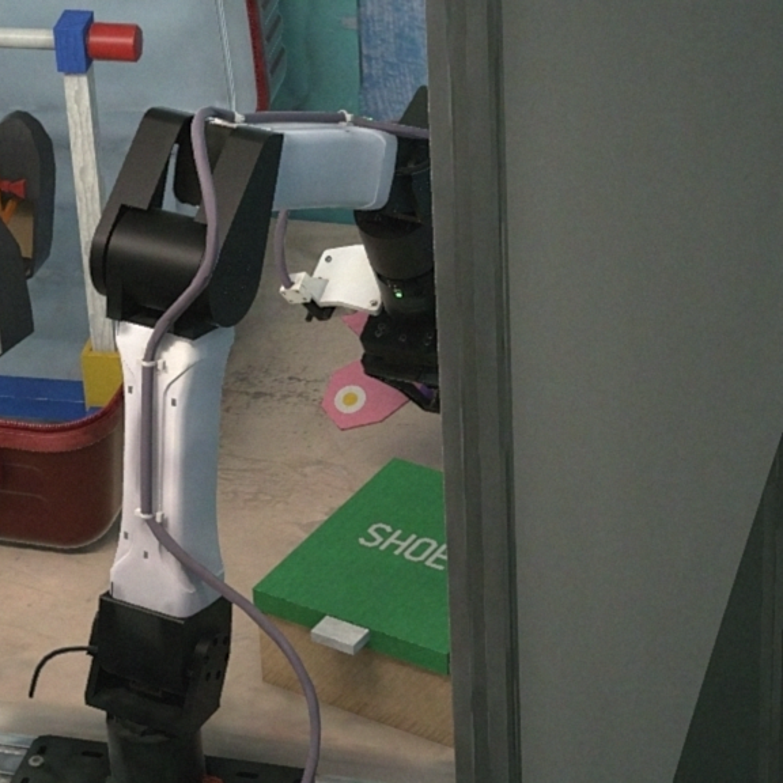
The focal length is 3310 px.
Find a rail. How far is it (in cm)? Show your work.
Location: (129, 49)
Endpoints: (85, 41), (142, 43)
Span in pixels = √((142 − 85)² + (43 − 41)²) = 57 px
Real span ≈ 4.1 cm
Depth = focal length × real span / span in pixels = 3310 × 4.1 / 57 = 238.1 cm
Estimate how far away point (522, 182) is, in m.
1.630
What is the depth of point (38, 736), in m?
2.283
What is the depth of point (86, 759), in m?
2.242
